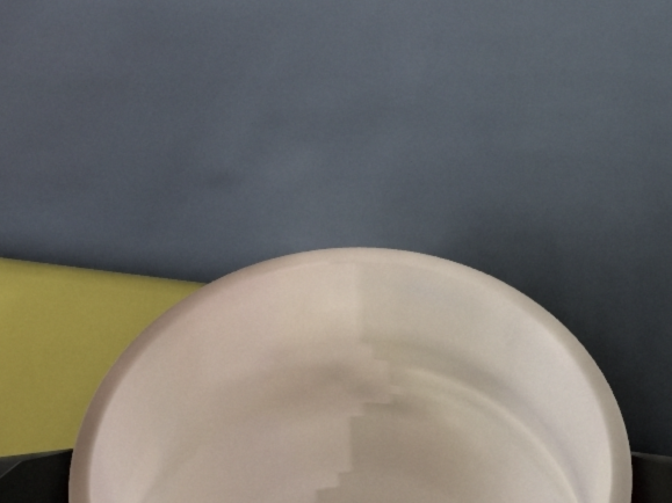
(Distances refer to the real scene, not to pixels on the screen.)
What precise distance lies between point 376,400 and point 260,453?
2.7cm

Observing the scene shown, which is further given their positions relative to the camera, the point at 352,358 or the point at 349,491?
the point at 349,491

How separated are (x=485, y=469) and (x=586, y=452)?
5.5 centimetres

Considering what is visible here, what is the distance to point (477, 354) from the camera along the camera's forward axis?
17.4 centimetres

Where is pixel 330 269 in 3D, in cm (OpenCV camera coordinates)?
(-0.1, 0.3, 17.0)

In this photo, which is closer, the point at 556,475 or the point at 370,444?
the point at 556,475

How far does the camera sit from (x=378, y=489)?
0.223 meters

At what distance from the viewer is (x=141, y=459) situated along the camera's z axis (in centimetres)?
16.6

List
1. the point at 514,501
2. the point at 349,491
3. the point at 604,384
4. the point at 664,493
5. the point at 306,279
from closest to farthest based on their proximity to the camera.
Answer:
the point at 664,493
the point at 604,384
the point at 306,279
the point at 514,501
the point at 349,491

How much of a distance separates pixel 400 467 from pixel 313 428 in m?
0.023

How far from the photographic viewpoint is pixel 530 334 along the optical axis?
0.524 ft

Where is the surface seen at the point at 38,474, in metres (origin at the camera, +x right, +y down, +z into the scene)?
(-0.037, 0.028, 0.130)

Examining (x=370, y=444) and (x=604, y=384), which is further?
(x=370, y=444)

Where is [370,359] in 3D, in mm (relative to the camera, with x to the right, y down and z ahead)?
(6, 20, 188)

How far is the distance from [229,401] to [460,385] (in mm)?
42

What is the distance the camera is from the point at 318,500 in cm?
22.4

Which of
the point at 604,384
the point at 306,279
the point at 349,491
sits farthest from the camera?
the point at 349,491

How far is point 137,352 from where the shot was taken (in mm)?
155

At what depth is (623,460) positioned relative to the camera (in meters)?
0.137

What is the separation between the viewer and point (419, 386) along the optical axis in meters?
0.193

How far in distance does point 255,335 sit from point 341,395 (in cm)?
3.4

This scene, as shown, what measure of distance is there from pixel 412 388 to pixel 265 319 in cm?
3.7

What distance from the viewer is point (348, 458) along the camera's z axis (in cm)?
21.8
